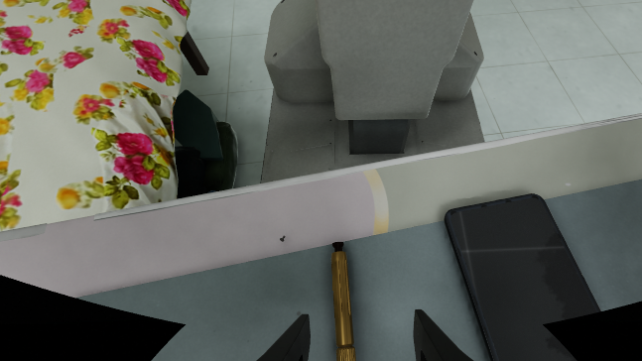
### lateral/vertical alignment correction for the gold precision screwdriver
0.4 inches to the left and 1.7 inches down

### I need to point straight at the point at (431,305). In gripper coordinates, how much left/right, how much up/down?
1.7 inches to the right and 1.5 inches down

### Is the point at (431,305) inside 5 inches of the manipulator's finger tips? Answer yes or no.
Yes

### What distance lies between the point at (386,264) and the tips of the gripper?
Approx. 3.0 inches

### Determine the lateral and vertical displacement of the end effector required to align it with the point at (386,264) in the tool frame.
0.6 inches to the right and 0.8 inches down

